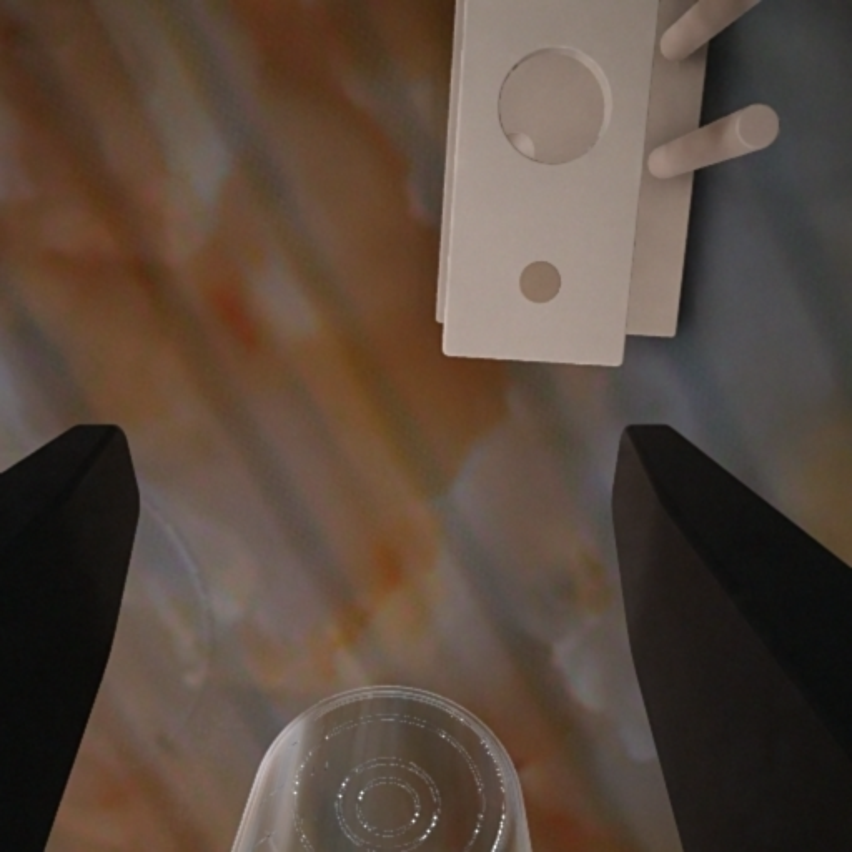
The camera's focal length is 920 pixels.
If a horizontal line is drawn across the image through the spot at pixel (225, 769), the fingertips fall above it.
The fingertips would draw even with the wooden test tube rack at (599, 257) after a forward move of 84 millimeters.
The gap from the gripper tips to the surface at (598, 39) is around 107 millimeters.
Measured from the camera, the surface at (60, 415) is 259 millimeters away.
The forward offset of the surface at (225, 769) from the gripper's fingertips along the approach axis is 98 millimeters.
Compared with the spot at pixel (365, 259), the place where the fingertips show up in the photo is lower.
